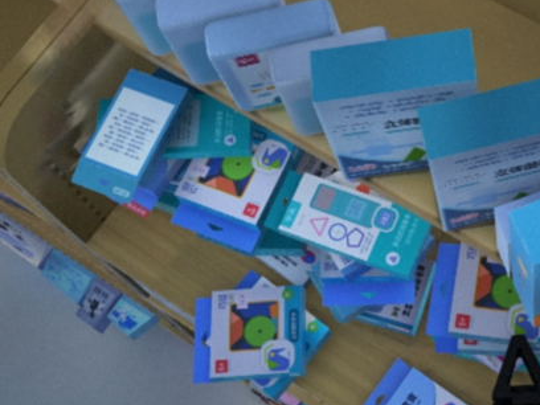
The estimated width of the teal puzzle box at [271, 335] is 15 cm.
